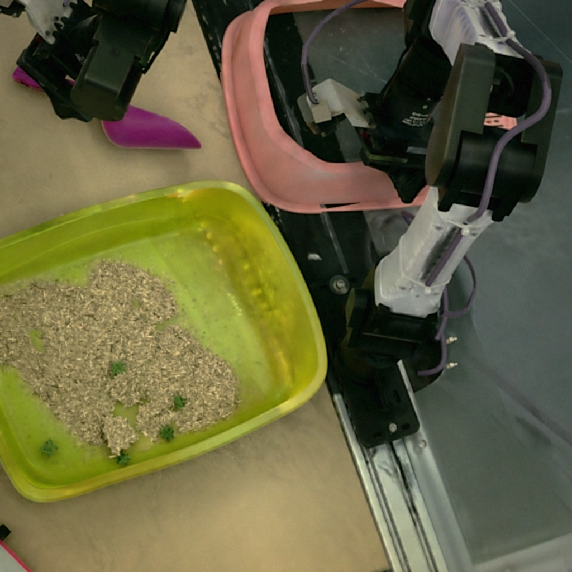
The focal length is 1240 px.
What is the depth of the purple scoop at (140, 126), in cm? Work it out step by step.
True span ≈ 9.6 cm
Edge pixels: (102, 126), (185, 127)
Span in the image = sqrt((185 - 102)^2 + (127 - 126)^2) = 83 px
Distance from the camera = focal length * true span / span in the image = 1240 * 9.6 / 83 = 143.4 cm
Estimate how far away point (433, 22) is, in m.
1.233
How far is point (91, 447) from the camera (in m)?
1.314
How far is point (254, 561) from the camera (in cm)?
131.6
